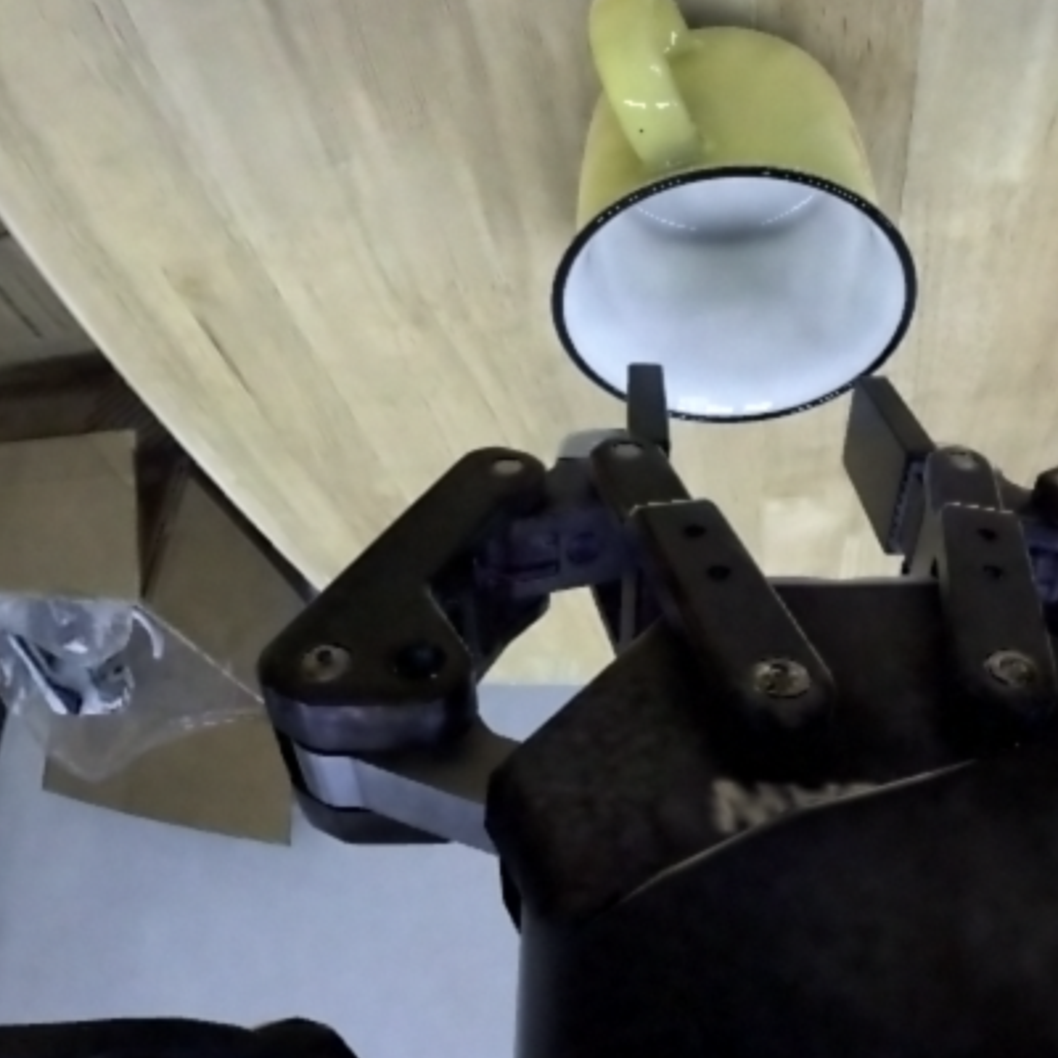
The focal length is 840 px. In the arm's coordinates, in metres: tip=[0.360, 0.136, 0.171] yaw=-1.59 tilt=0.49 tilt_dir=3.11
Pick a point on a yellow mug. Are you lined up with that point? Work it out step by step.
Yellow mug: at (683, 136)
Spot straight below the gripper: (725, 106)
Gap right in the picture ≈ -0.017 m
Gap up in the picture ≈ 0.031 m (measured in the arm's xy plane; from this camera angle, the point appears below the landing spot)
Picture right, in the arm's axes = (cos(yaw), sin(yaw)) = (cos(-1.59), sin(-1.59)) = (-0.019, -1.000)
Picture up, in the arm's axes = (-sin(yaw), cos(yaw)) = (1.000, -0.019)
Move = gap right * picture right + gap up * picture up = -0.017 * (-0.019, -1.000) + 0.031 * (1.000, -0.019) = (0.031, 0.016) m
Target = tip + move = (0.360, 0.136) + (0.031, 0.016) = (0.391, 0.152) m
Distance to move = sqrt(0.031^2 + 0.016^2) = 0.035 m
Lined up (within 0.02 m)? 0.035 >= 0.02, so no
